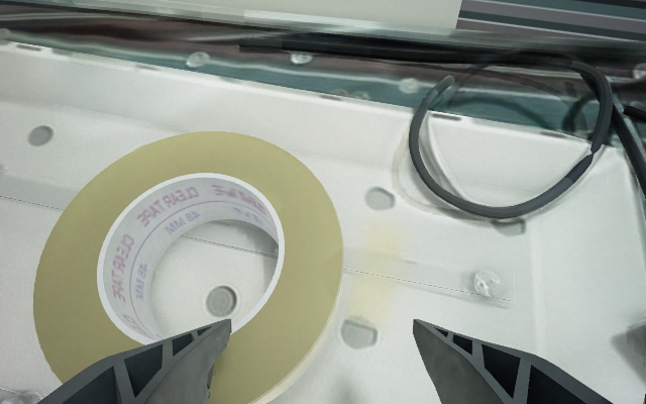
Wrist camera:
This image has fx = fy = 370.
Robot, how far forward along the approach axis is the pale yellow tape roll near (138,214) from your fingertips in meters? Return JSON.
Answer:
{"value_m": 0.069}
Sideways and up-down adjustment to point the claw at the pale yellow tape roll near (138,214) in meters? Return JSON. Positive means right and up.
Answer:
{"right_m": -0.088, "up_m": 0.021}
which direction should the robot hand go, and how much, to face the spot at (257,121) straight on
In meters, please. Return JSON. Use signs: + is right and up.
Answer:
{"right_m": -0.042, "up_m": 0.068}
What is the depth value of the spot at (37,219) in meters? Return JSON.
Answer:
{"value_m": 0.225}
